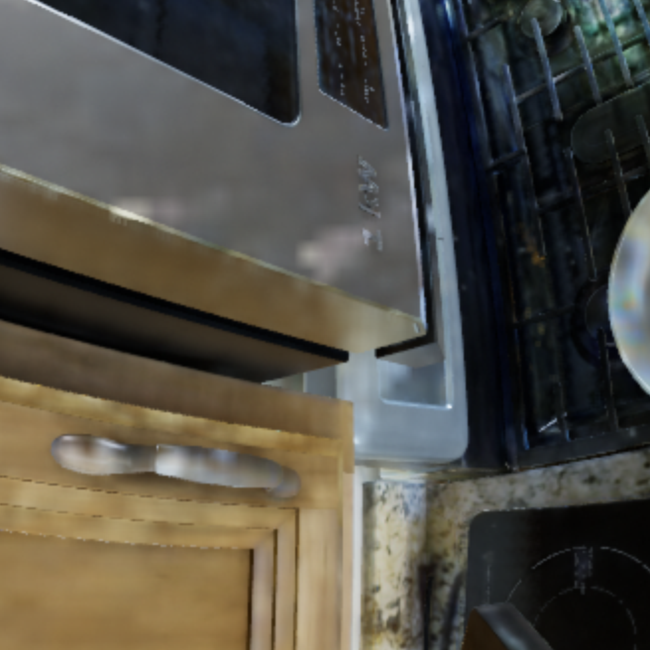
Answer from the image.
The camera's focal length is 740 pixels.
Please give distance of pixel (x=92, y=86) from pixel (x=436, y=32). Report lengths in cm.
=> I get 92.4 cm.
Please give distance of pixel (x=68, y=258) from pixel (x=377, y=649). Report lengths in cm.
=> I get 72.3 cm.
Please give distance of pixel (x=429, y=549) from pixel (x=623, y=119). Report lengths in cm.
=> I get 57.7 cm.
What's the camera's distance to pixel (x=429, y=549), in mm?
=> 921 mm.
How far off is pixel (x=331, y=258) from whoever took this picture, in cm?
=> Estimated at 28.0 cm.
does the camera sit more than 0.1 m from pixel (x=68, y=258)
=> yes
